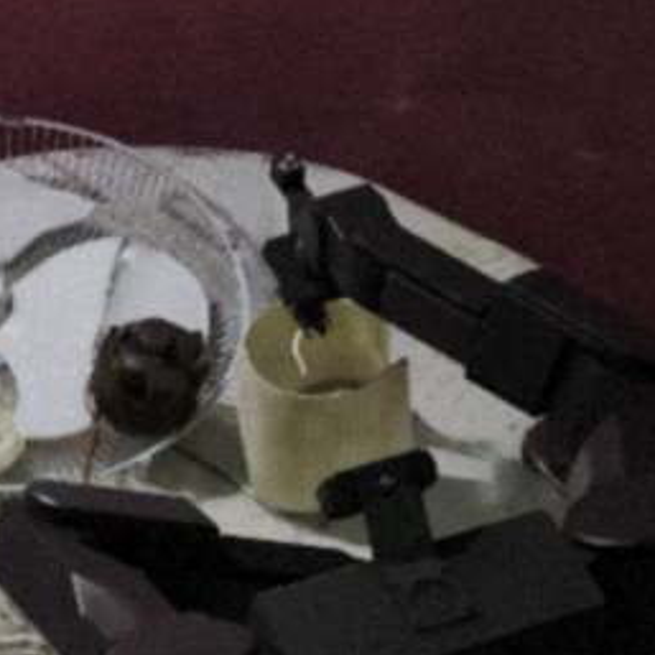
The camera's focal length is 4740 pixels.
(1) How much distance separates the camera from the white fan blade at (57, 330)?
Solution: 4.6m
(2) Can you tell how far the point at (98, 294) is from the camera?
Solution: 4.7m
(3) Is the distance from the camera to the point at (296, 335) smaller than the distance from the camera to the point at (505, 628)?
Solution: no
